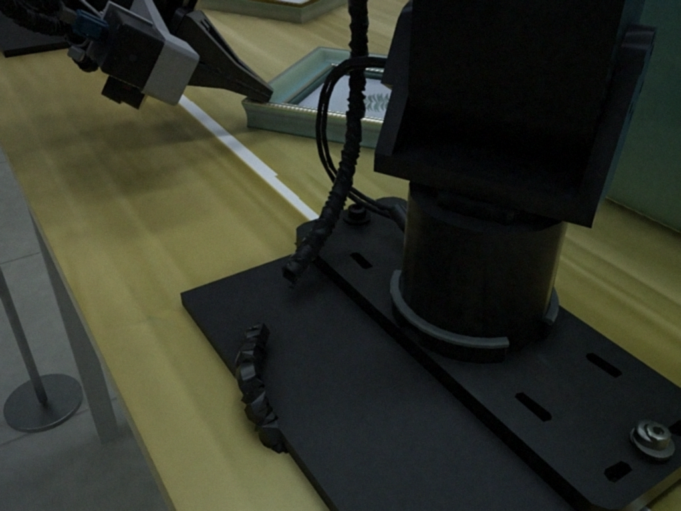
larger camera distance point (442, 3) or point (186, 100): point (186, 100)
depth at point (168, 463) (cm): 23
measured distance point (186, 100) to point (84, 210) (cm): 18
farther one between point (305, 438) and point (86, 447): point (86, 447)
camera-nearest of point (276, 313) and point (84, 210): point (276, 313)
